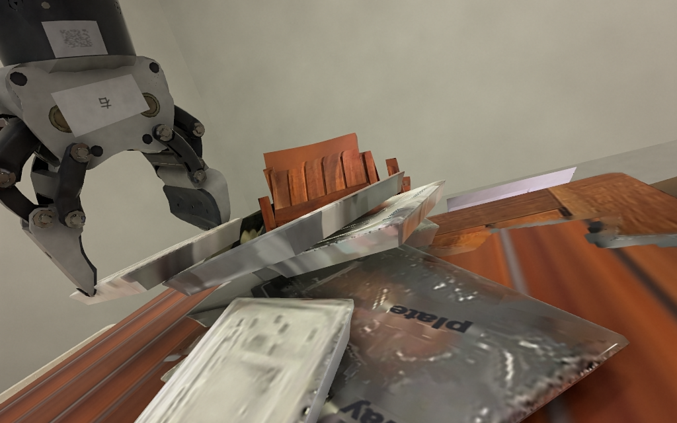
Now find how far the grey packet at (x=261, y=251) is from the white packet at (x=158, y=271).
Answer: I get 65 millimeters.
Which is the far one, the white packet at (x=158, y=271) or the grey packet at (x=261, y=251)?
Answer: The white packet sits farther back.
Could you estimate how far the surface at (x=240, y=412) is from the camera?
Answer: It's about 98 millimeters away.
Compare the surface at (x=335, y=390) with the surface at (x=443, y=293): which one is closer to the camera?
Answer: The surface at (x=335, y=390) is closer.
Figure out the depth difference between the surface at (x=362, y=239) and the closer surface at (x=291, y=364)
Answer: About 44 millimeters.
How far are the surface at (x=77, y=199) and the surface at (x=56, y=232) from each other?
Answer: I get 20 millimeters.
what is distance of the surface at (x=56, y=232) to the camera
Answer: Its depth is about 168 millimeters.
